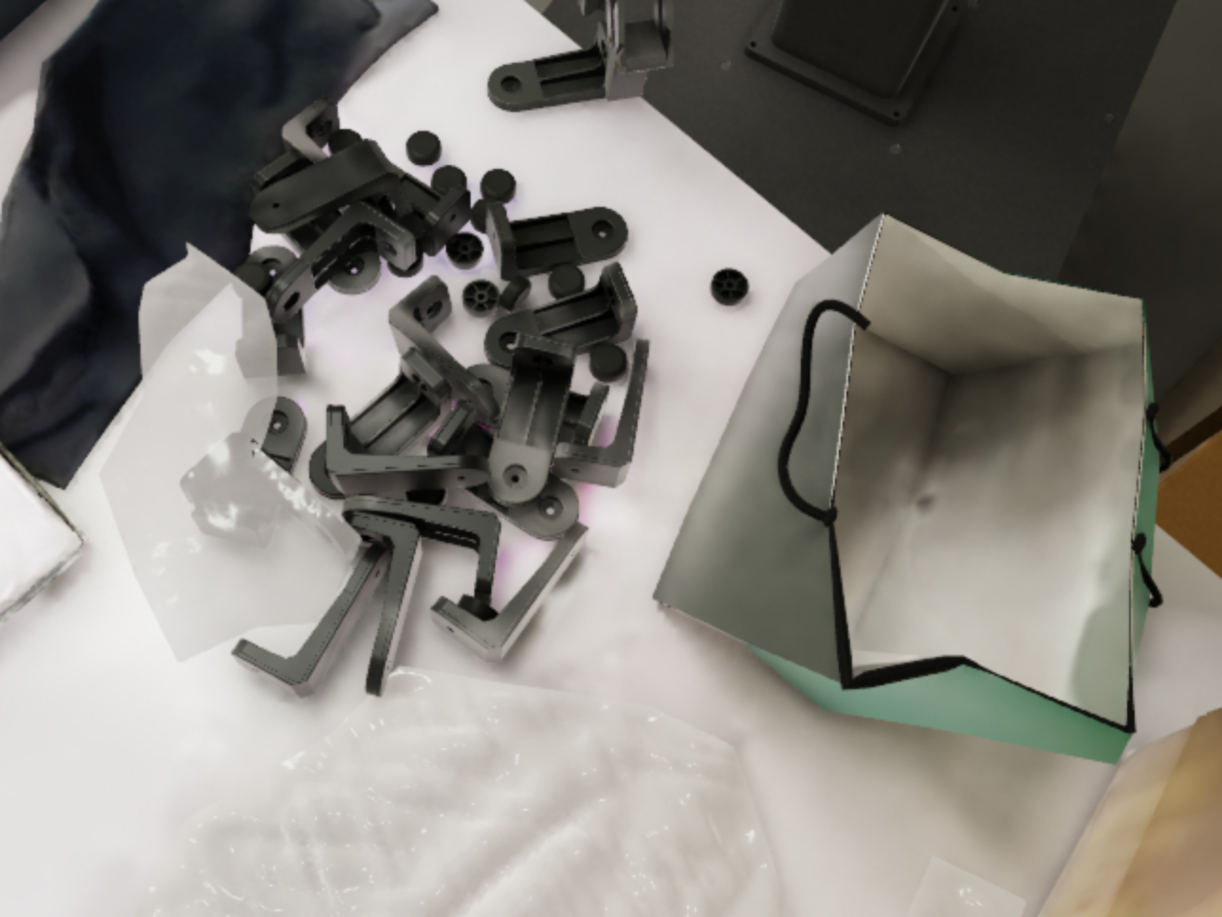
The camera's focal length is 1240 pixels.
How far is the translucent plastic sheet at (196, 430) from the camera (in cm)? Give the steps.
True size ≈ 19.2 cm
Endpoints: (142, 296), (275, 626)
Size in pixels = √((275 − 142)² + (626 − 296)²) = 356 px
Distance = focal length × true size ÷ size in pixels = 1240 × 19.2 ÷ 356 = 66.9 cm
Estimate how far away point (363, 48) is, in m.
0.822
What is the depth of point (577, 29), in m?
1.261
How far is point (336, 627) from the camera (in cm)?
62.0
